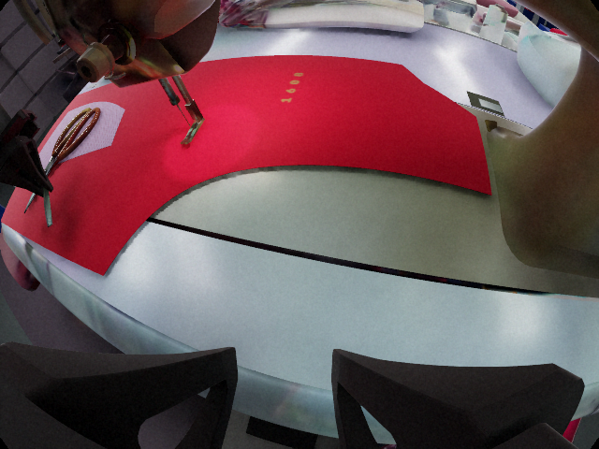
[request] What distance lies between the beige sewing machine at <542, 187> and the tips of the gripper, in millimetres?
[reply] 218
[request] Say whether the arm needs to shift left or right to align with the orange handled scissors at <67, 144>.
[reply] left
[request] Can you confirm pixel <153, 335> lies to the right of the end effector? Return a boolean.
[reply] False
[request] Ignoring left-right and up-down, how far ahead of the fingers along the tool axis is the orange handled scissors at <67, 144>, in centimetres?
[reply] 18.5
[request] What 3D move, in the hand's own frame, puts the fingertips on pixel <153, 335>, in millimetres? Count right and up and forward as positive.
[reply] -102, -29, 69
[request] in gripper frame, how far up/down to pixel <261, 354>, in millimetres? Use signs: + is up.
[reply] -28
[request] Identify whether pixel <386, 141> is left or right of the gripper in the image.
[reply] right
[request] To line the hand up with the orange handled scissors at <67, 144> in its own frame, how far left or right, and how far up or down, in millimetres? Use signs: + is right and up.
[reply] -366, 183
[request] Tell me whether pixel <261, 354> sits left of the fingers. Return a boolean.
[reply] True
